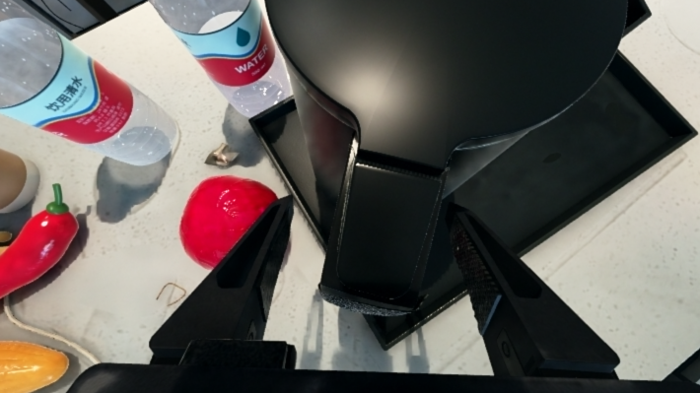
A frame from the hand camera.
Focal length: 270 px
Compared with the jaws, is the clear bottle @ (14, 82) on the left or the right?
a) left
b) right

a

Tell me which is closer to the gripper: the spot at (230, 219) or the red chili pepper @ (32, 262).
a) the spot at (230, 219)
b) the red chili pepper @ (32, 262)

a

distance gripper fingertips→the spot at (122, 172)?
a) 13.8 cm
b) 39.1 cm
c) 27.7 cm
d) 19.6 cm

c

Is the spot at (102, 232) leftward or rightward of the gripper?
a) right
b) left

b

